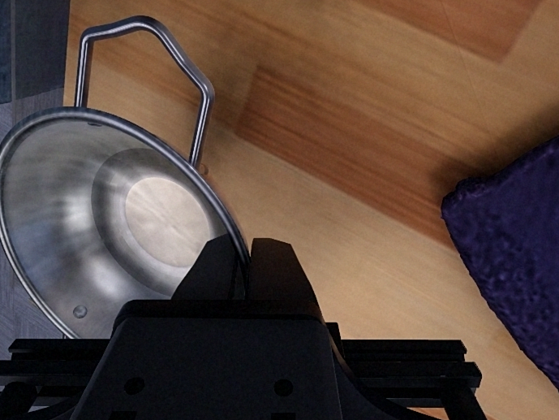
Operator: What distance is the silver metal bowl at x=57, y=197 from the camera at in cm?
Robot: 15
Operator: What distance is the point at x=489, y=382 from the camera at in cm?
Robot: 17
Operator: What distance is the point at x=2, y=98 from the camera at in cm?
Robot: 19
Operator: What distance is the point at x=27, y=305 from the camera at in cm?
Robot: 144
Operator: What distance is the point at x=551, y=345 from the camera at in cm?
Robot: 14
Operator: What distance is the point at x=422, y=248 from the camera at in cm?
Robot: 15
